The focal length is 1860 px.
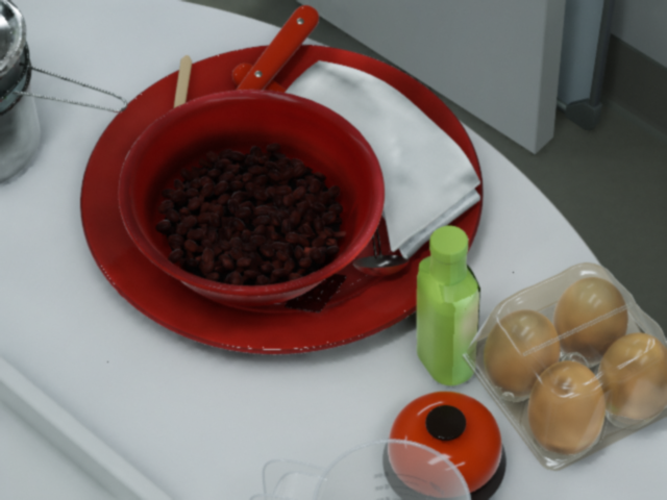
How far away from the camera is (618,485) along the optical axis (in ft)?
3.53

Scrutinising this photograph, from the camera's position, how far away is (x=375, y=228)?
112.7 cm

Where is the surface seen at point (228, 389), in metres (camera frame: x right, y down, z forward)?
(-0.063, 0.084, 1.127)

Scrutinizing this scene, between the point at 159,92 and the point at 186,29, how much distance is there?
0.278 ft

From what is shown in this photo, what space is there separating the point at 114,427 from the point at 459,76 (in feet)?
3.87

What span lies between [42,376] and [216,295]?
0.12 m

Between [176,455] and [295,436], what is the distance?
0.07 metres

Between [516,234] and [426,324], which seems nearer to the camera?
[426,324]

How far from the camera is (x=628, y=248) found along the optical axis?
2122 millimetres

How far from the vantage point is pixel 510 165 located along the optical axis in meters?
1.23

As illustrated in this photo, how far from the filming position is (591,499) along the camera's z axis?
1.07 meters

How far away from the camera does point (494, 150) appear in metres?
1.24

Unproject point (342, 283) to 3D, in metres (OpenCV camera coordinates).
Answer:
(0.006, 0.021, 1.171)

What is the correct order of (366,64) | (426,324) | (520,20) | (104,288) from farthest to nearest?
(520,20) > (366,64) > (104,288) > (426,324)

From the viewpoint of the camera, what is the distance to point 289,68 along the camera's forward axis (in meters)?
1.27

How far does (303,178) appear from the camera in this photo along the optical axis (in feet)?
3.92

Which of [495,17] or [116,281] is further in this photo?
[495,17]
